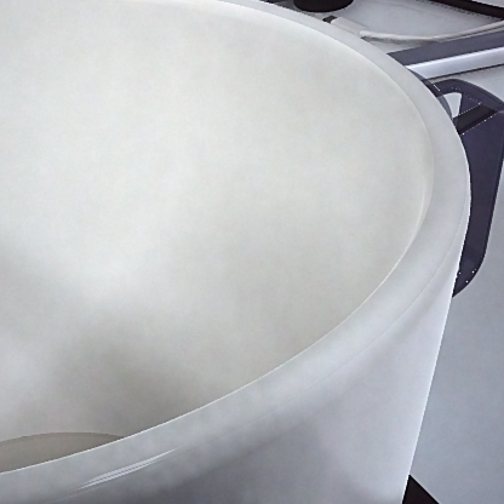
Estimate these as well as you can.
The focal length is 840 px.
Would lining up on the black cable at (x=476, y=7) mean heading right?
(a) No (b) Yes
(b)
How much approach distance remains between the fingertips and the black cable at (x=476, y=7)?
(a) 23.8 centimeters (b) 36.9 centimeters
(b)
